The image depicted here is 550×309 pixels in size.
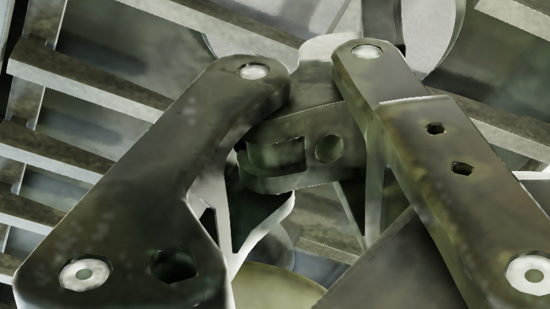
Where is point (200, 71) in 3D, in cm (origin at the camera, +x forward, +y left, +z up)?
(40.1, 3.9, 4.3)

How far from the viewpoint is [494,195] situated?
0.087 meters

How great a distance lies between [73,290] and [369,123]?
0.154ft

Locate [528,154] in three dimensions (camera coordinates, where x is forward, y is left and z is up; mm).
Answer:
(346, -115, 0)

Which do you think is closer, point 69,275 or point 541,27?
point 69,275

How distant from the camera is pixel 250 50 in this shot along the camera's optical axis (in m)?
0.316

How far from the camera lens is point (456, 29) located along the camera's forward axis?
34.7cm

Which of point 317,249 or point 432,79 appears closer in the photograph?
point 432,79

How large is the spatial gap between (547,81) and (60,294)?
1.079ft

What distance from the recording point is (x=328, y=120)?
123 millimetres

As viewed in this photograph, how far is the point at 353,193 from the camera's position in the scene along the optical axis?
0.131 m

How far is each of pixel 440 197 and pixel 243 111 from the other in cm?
3.6

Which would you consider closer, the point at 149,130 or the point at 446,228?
the point at 446,228

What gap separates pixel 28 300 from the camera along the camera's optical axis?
3.28 inches

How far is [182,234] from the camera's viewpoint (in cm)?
9.0

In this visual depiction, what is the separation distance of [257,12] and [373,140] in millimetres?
241

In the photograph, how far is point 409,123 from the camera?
0.100 meters
